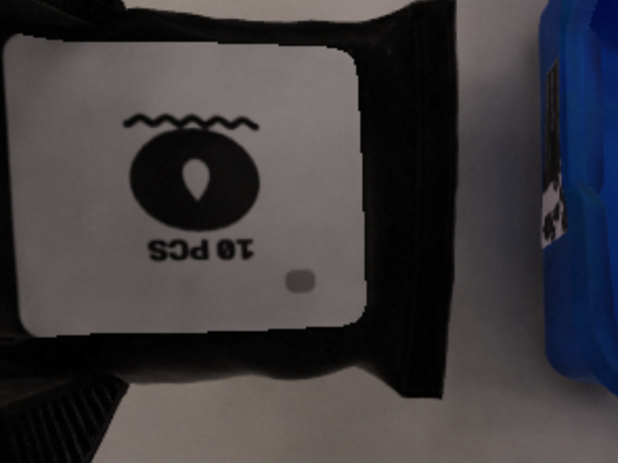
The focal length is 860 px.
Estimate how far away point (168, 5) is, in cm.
35.8
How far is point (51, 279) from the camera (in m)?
0.157
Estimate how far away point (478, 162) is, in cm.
40.3
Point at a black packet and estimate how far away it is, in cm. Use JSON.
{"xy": [122, 195], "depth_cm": 15.7}
